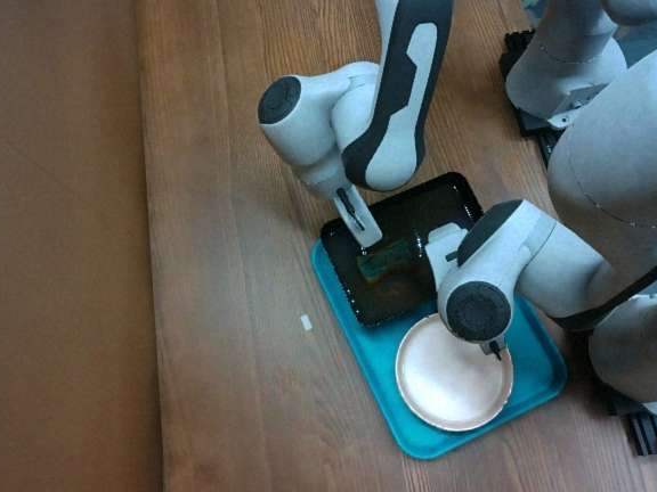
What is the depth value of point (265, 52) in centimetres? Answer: 112.2
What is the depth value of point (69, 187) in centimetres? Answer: 73.0
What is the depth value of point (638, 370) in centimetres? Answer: 75.3
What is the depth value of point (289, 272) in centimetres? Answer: 96.8
